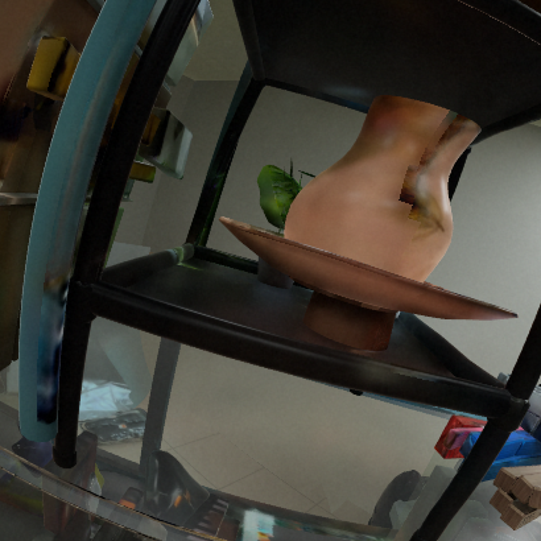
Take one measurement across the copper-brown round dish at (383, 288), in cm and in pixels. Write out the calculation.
Actual size ≈ 16.8 cm
Endpoints: (239, 240), (478, 320)
Size in the image = sqrt((478 - 239)^2 + (320 - 240)^2) = 252 px
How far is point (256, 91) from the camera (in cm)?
45.3
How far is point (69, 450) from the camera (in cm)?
22.2
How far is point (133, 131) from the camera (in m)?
0.18
